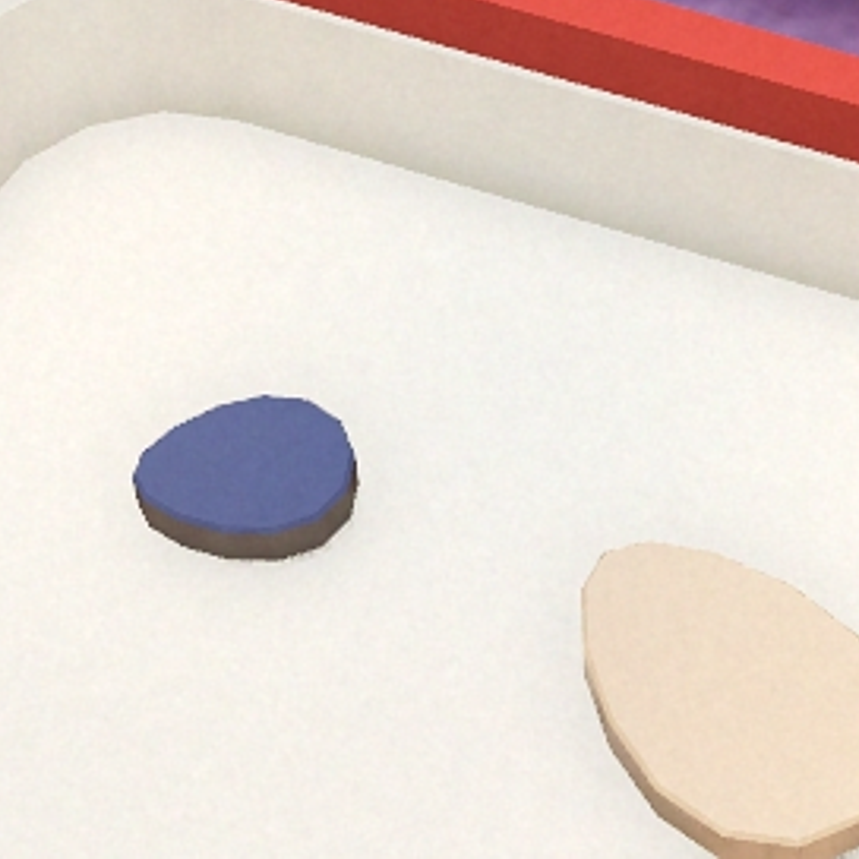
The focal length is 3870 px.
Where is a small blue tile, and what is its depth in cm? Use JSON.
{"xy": [219, 500], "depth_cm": 25.8}
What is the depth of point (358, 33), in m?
0.274
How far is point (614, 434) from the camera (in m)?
0.266
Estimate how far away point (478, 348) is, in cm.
27.0
